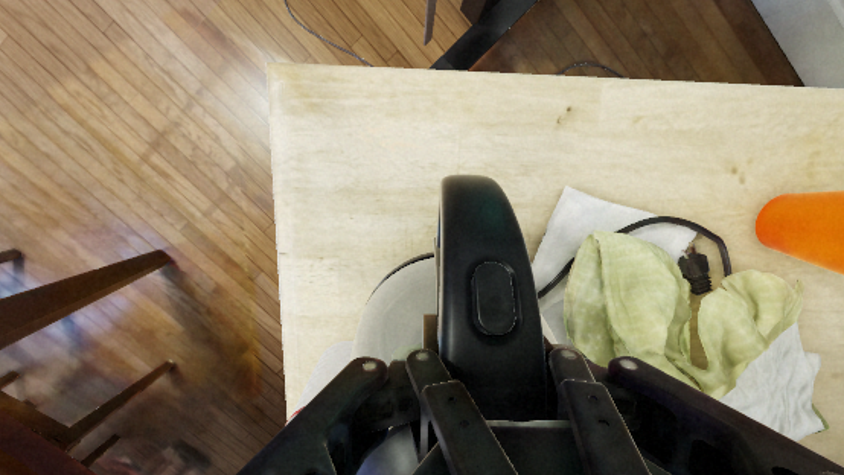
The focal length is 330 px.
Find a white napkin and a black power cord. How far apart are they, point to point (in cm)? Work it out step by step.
White napkin: at (567, 213), depth ≈ 29.4 cm
Black power cord: at (696, 274), depth ≈ 31.7 cm
Offset across the image ≈ 14.6 cm
Depth offset = 31.7 − 29.4 = 2.3 cm
Total distance = √(offset across the image² + depth offset²) = √(14.6² + 2.3²) = 14.8 cm
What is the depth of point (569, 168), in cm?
31.2
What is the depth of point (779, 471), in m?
0.073
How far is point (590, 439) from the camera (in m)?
0.075
